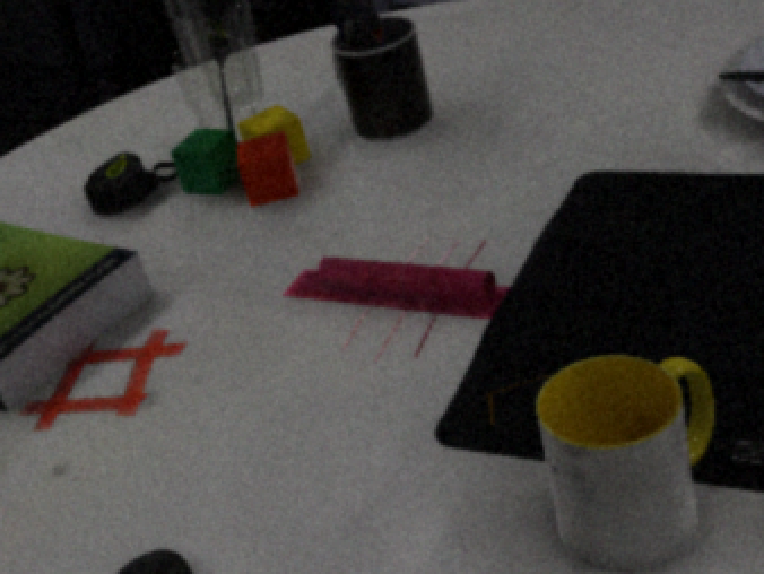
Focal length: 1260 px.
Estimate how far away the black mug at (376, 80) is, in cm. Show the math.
True size ≈ 8.5 cm
Opposite edges: (341, 88), (424, 70)
Apparent size = sqrt((424 - 341)^2 + (88 - 70)^2) = 85 px
Distance = focal length * true size / apparent size = 1260 * 8.5 / 85 = 126.0 cm
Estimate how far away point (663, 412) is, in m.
0.743
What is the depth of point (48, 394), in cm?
103.7
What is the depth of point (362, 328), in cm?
100.6
